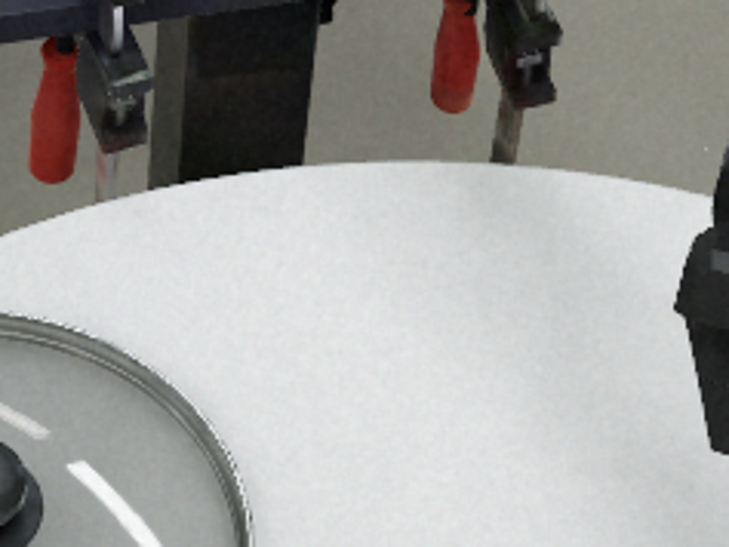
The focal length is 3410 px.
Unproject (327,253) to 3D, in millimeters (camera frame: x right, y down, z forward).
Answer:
(-17, -9, 1599)

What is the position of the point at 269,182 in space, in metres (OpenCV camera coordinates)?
(-0.045, -0.043, 1.622)

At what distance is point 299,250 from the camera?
1.598m

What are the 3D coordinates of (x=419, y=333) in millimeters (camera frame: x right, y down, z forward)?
(26, 28, 1575)

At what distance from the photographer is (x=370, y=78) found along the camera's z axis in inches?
106.16

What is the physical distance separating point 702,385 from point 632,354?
10.37 inches

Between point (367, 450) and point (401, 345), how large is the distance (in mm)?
63

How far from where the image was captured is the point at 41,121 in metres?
1.705

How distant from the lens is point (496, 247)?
161.4cm

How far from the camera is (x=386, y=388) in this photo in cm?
155.3

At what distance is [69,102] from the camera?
1699 millimetres

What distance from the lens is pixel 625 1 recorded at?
278.2cm

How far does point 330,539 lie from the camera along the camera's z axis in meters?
1.497

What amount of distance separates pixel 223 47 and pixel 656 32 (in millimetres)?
1061

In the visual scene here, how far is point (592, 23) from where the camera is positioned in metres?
2.763
